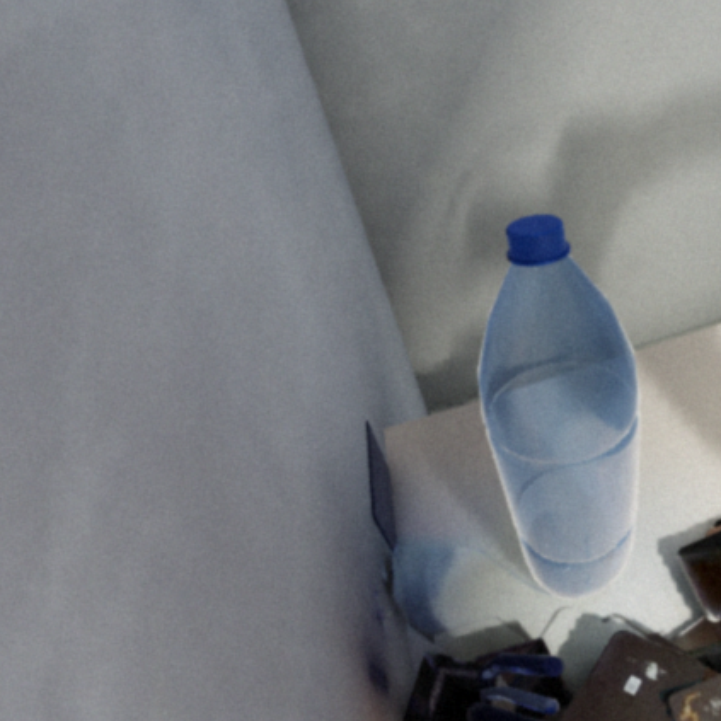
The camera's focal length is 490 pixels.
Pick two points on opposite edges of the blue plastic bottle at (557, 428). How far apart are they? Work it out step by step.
Real size ≈ 9.7 cm
Opposite edges: (489, 440), (640, 415)
Size in the image = √((640 − 489)² + (440 − 415)²) = 153 px
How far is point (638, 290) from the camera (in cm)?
156.2
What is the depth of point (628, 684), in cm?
28.5
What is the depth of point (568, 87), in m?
1.163
